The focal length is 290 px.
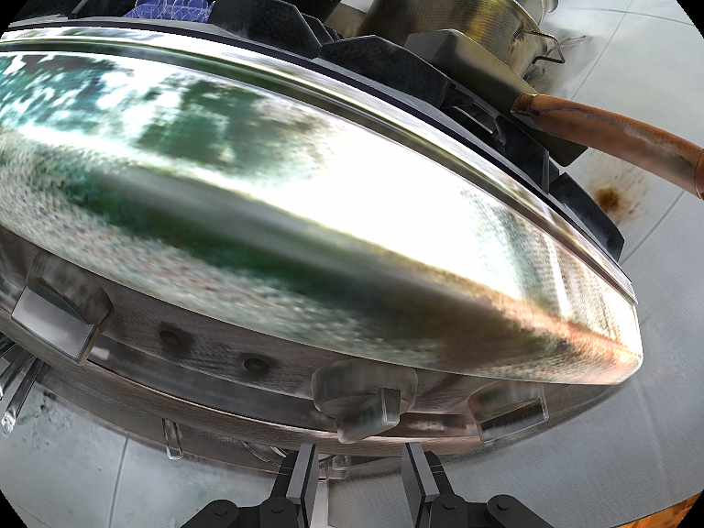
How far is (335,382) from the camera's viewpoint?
5.43 inches

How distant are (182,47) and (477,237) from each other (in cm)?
12.3

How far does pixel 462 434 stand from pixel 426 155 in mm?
243

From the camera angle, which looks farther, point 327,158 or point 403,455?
point 403,455

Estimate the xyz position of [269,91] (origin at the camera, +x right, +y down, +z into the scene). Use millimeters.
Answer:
(-26, -55, 78)

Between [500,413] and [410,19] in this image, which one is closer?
[500,413]

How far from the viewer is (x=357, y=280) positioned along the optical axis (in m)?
0.067

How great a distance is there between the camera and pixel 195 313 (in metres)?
0.118

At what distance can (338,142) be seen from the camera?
0.263 feet

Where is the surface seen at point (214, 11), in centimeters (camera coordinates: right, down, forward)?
(-8.5, -15.7, 11.5)

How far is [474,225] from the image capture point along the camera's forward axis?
0.091 m

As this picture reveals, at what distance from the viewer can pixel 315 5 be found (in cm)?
31.6

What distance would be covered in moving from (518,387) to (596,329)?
0.077 meters

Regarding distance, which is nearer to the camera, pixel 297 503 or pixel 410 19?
pixel 297 503

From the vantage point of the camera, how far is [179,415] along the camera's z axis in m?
0.185

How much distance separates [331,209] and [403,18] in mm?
409

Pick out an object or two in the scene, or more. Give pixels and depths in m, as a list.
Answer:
- wooden-handled pan (583,126): 0.104 m
- silver stove knob (354,384): 0.134 m

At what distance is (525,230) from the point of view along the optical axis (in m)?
0.107
